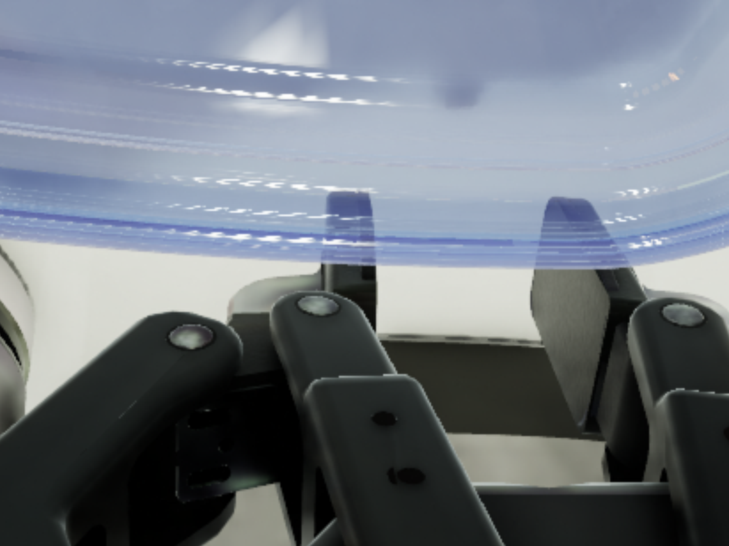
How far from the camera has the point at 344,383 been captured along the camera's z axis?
101 mm

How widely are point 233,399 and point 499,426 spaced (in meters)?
0.187

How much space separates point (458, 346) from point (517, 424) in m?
0.029

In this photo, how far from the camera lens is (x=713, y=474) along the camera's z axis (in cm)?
9.2

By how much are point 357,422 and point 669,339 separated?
4.5cm

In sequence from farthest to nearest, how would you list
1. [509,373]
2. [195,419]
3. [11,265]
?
1. [509,373]
2. [11,265]
3. [195,419]

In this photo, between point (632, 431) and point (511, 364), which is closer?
point (632, 431)

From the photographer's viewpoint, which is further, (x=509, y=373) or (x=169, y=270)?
(x=509, y=373)

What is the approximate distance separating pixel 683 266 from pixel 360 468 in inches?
8.50

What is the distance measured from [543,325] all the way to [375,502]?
0.089m

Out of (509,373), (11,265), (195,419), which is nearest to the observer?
(195,419)

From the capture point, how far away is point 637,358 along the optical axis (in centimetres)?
12.1

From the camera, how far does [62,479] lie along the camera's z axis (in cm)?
9.4

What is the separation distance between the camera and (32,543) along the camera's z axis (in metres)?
0.086

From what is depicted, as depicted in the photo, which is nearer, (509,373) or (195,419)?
(195,419)

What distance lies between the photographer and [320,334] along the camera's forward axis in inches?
4.62

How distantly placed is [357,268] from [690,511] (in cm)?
5.9

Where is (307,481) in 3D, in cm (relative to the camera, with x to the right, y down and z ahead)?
(-0.6, 2.2, 10.6)

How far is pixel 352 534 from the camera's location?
0.272 ft

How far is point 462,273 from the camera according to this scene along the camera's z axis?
0.923ft

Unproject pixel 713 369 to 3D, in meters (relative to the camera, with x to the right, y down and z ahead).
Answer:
(0.039, 0.011, 0.116)

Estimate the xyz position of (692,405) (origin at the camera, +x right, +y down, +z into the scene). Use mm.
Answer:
(32, 13, 102)

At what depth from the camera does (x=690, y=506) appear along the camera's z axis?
90 mm
